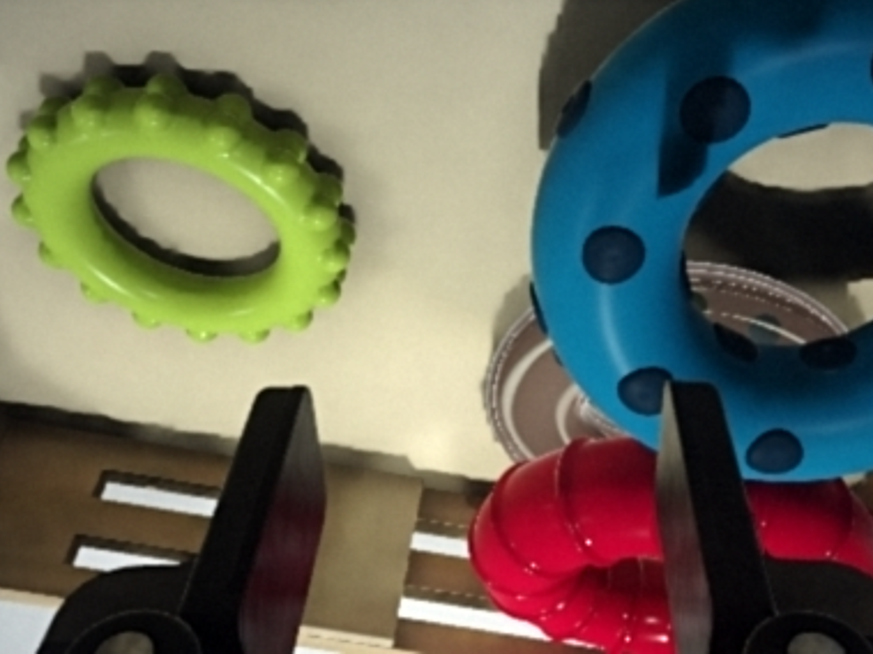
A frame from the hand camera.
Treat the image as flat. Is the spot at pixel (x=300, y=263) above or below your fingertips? Above.
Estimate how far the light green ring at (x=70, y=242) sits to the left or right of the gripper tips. 8.8 centimeters left.
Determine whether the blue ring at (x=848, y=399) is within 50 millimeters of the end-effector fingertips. No.
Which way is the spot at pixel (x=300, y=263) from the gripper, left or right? Left.
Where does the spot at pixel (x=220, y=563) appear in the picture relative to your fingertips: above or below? Below.
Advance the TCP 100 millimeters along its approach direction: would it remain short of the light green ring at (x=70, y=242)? No.
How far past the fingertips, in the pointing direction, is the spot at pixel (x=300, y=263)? 7.3 centimeters.
